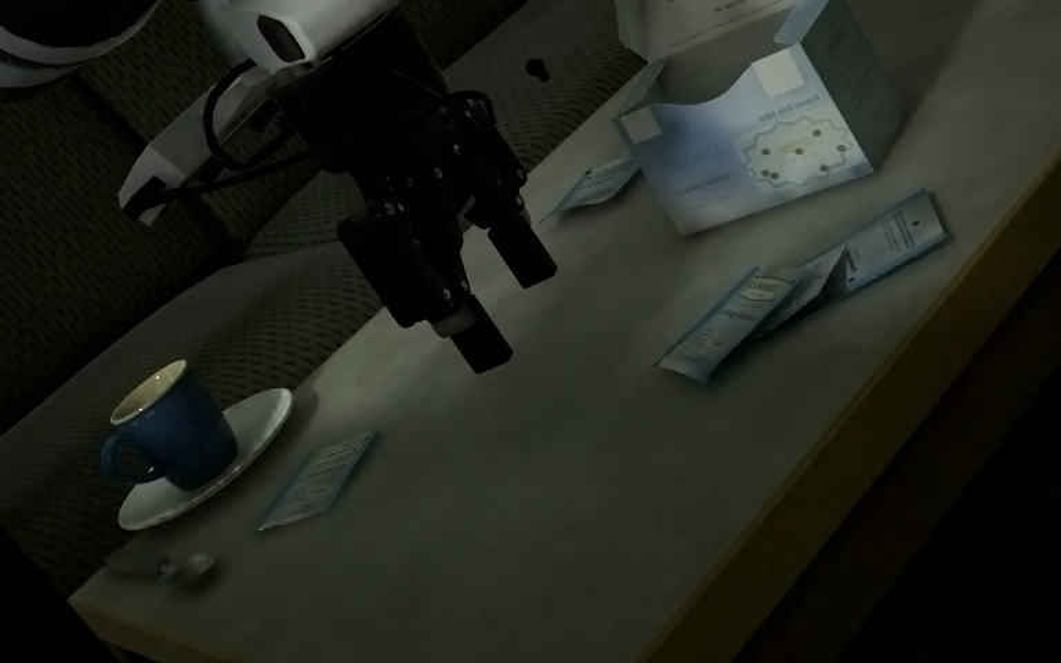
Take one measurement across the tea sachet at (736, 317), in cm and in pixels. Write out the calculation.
Physical size ≈ 7.3 cm
Edge pixels: (682, 372), (787, 268)
Apparent size = sqrt((787 - 682)^2 + (372 - 268)^2) = 148 px
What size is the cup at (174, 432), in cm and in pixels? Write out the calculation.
Physical size ≈ 8.2 cm
Edge pixels: (109, 476), (217, 404)
Apparent size = sqrt((217 - 109)^2 + (476 - 404)^2) = 130 px
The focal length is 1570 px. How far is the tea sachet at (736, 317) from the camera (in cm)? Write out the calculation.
Distance = focal length * physical size / apparent size = 1570 * 7.3 / 148 = 77.4 cm
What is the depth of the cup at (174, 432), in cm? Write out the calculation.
Distance = focal length * physical size / apparent size = 1570 * 8.2 / 130 = 99.0 cm
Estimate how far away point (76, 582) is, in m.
1.101
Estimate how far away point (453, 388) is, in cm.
92.4
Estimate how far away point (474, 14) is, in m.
1.921
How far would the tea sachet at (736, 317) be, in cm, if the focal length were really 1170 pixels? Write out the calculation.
Distance = focal length * physical size / apparent size = 1170 * 7.3 / 148 = 57.7 cm
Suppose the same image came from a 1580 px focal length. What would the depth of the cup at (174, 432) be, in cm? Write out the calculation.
Distance = focal length * physical size / apparent size = 1580 * 8.2 / 130 = 99.7 cm
